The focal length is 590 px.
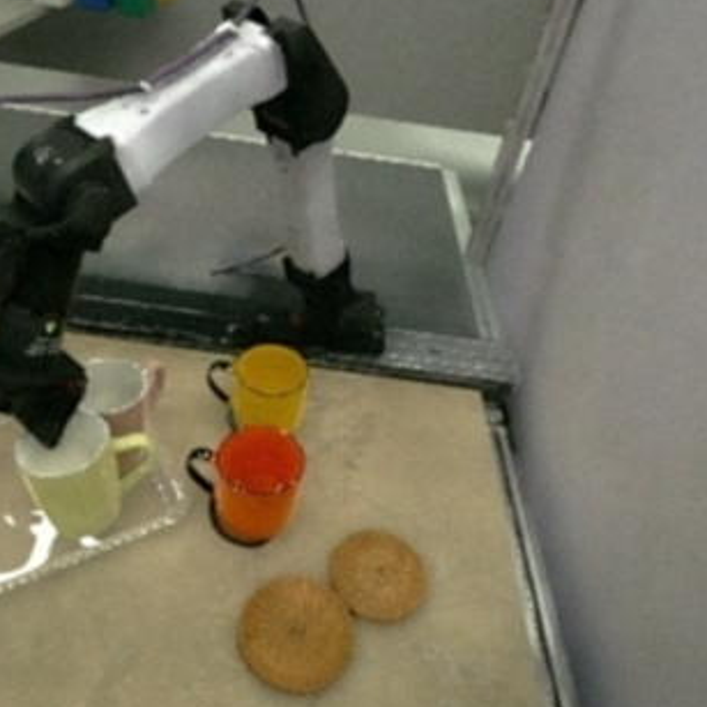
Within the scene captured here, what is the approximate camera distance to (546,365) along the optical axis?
2.639 feet

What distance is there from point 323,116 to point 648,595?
52.5 cm

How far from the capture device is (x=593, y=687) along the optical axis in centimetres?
60.0

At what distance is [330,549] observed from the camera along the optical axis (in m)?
0.630

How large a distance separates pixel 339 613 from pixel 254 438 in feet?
0.638

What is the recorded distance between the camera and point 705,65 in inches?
22.00

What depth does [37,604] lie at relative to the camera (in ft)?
1.736

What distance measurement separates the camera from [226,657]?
52.9 centimetres

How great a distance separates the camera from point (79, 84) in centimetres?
161.2

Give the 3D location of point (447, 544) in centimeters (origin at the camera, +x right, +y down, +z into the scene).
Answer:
(9.8, 21.0, 66.2)

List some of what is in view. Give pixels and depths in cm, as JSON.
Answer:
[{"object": "light green cup", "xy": [70, 480], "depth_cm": 50.5}, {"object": "orange cup", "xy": [261, 500], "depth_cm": 56.7}, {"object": "yellow cup", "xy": [282, 397], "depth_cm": 66.8}]

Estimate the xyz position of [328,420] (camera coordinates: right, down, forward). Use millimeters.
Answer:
(-39, 87, 769)

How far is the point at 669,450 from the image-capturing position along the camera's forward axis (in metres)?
0.536
